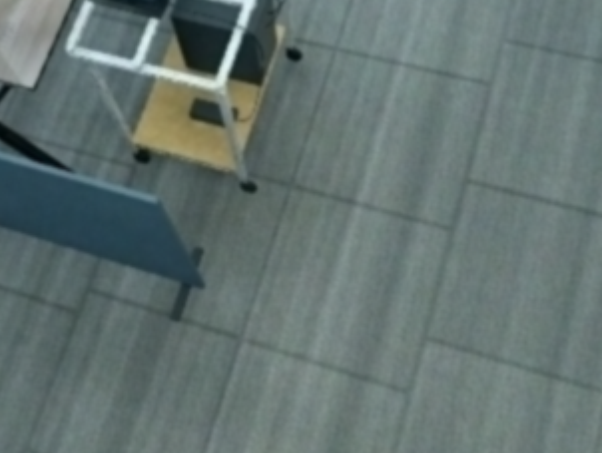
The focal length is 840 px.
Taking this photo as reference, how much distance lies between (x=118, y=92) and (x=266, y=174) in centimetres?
58.2

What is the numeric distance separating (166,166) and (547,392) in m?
1.297

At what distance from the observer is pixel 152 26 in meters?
1.996

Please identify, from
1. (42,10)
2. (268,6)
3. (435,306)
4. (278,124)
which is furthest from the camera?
(278,124)

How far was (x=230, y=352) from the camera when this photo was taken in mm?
2460

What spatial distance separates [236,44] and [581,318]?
4.147ft

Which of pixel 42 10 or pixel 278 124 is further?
pixel 278 124

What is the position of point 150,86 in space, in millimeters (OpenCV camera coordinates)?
(-501, -466, 2737)

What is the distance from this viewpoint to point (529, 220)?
2.563 metres

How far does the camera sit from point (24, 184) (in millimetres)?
1940

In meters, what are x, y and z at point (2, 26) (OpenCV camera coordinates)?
(-0.740, -0.497, 1.996)

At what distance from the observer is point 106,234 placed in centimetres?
217.8

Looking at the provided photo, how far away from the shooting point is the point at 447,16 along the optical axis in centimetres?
278.3

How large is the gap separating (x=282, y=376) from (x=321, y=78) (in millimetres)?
964

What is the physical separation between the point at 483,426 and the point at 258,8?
1298mm

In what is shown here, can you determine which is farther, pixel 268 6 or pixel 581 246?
pixel 581 246

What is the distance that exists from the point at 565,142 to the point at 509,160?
6.92 inches

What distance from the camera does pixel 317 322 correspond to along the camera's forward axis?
2482mm

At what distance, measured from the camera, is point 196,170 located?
103.92 inches

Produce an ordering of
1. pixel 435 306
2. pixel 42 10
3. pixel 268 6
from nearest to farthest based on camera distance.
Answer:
1. pixel 42 10
2. pixel 268 6
3. pixel 435 306

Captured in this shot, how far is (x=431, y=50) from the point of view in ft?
9.011

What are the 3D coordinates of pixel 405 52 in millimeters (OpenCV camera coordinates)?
(335, -563, 2747)
